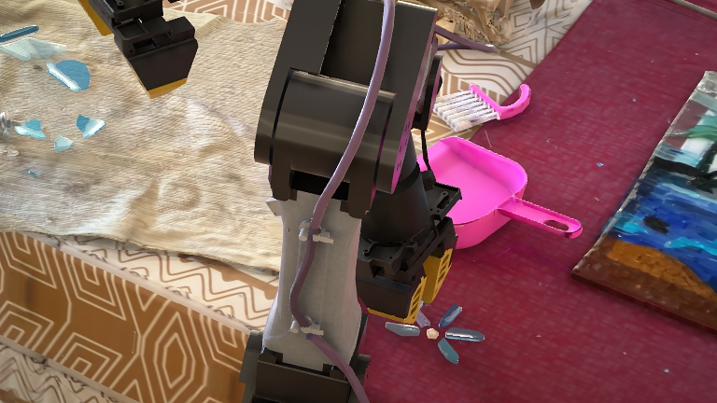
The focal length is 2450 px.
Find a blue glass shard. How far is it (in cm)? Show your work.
Location: (73, 72)
Edge pixels: (50, 75), (90, 75)
Span in the image = 90 - 50 = 40 px
Real span: about 3.6 cm
Distance = focal length * real span / span in the image = 2450 * 3.6 / 40 = 220.5 cm
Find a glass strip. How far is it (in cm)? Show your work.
Location: (415, 332)
Edge pixels: (385, 327), (418, 332)
Span in the image = sqrt((418 - 385)^2 + (332 - 327)^2) = 33 px
Real span: about 2.7 cm
Distance = focal length * real span / span in the image = 2450 * 2.7 / 33 = 200.5 cm
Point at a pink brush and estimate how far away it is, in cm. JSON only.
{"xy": [451, 109], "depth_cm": 224.8}
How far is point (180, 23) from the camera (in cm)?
199.1
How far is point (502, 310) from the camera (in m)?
2.038
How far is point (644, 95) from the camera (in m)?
2.322
